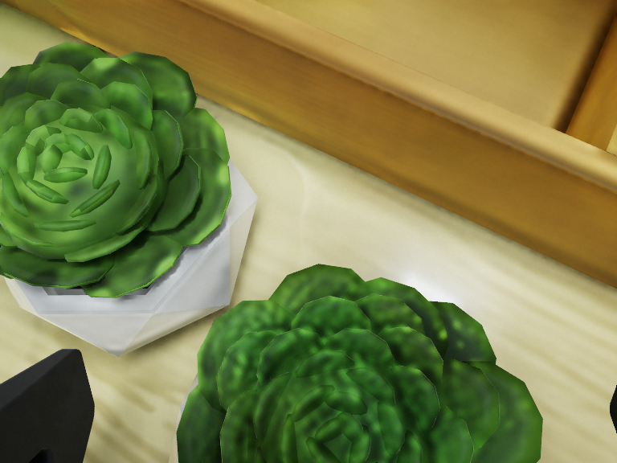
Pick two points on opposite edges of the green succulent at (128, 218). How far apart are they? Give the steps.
Actual size ~ 7.2 cm
Edges: (128, 54), (128, 352)
Size in the image = 352 - 54 = 298 px
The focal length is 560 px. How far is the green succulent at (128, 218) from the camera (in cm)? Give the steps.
Depth = focal length * actual size / size in the image = 560 * 7.2 / 298 = 13.5 cm
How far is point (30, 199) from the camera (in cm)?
11.5
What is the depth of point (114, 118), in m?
0.118
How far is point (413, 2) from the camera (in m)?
0.187
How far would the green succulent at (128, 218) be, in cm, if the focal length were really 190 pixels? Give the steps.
Depth = focal length * actual size / size in the image = 190 * 7.2 / 298 = 4.6 cm
